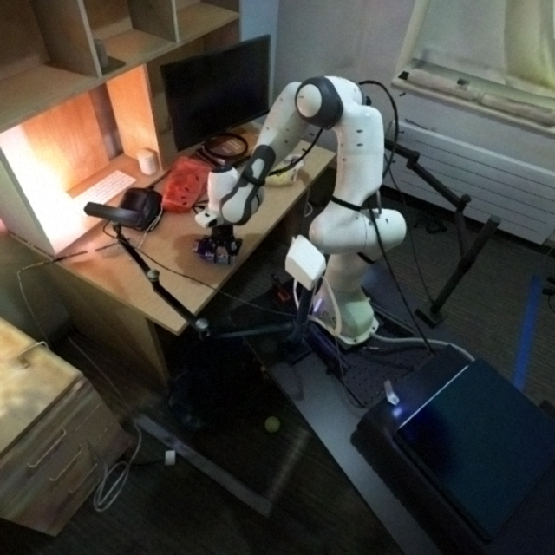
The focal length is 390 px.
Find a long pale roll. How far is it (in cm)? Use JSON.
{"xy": [469, 96], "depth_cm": 235.0}
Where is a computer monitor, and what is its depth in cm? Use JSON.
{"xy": [222, 81], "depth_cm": 158.7}
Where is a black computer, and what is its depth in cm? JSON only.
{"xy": [501, 428], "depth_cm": 96.7}
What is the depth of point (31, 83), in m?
1.21
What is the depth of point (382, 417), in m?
1.00
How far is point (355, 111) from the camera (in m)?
0.90
